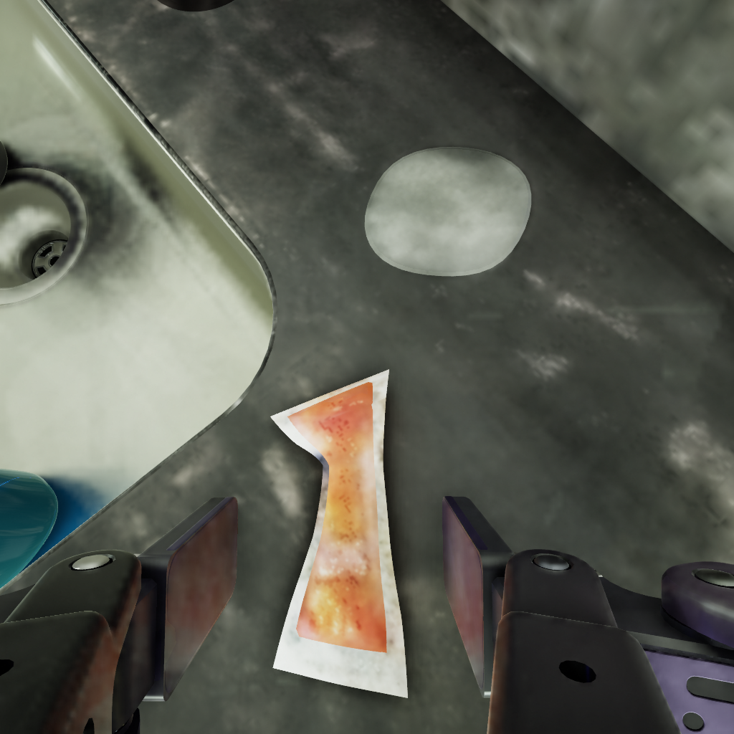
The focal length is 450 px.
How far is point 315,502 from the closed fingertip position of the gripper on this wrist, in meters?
0.032

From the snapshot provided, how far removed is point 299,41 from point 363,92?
0.118ft

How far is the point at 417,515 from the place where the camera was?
137mm

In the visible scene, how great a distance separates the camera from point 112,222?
0.333m

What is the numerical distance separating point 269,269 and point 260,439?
0.059 meters

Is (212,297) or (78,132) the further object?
(78,132)

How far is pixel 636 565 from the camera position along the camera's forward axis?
13.2 cm

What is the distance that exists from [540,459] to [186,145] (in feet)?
0.555

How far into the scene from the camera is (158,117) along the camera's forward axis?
0.575 feet

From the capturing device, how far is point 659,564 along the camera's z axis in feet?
0.431

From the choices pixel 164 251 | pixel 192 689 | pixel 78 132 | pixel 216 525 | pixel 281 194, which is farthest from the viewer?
pixel 78 132

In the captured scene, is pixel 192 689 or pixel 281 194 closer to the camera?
pixel 192 689

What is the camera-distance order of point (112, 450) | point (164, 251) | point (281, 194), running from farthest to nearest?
point (164, 251)
point (112, 450)
point (281, 194)

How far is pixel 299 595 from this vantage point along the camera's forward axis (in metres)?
0.129

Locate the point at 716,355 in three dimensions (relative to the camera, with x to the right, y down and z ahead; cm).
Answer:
(11.2, -0.4, 14.5)

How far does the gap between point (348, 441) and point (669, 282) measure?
0.119m

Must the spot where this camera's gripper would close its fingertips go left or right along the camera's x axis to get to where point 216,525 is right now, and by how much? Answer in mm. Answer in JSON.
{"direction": "left", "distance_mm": 24}

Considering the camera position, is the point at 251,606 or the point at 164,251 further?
the point at 164,251

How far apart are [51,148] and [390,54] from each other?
1.023ft

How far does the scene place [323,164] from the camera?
167mm

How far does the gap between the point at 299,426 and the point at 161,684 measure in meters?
0.077

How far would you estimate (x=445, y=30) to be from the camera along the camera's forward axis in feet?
0.589

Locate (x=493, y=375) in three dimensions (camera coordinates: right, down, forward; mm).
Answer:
(41, 3, 146)

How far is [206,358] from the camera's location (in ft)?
0.996

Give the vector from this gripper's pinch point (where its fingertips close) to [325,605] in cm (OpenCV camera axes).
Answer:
(-0.5, 2.5, 1.7)

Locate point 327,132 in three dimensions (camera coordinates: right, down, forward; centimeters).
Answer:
(-1.5, -8.8, 17.1)

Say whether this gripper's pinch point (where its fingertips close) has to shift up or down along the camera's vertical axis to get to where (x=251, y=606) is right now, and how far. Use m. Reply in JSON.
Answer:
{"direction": "down", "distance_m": 0.029}
